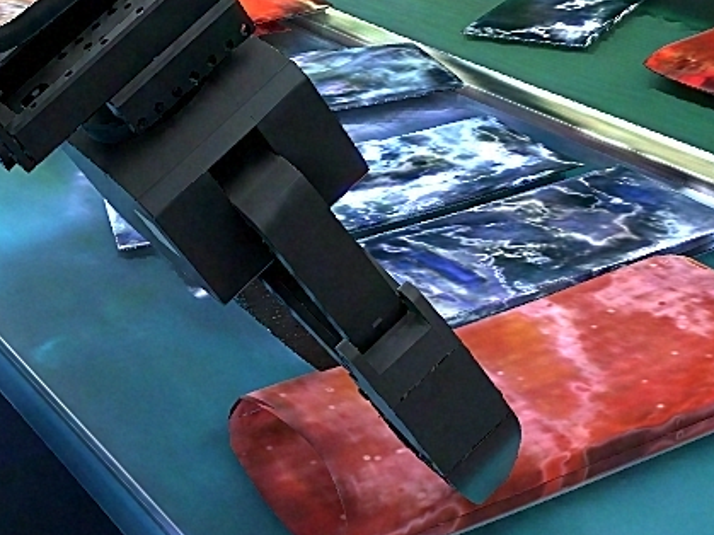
1. More than 60 cm between the camera and the dark marbled packet @ (534, 12)? Write 1 for yes and 0 for no.
1
2. The red marbled sleeve @ (643, 360) is how far from the camera? In centimeters, please.
51.8 cm
3. What's the depth to the point at (191, 529)? In centimeters, please.
47.8 cm
4. Of the point at (256, 222) and the point at (275, 448), which sits deeper in the scene?
The point at (275, 448)
5. Measure the straight-line distance from the red marbled sleeve @ (643, 360) to the point at (256, 222). In centimeters, please.
19.4 cm
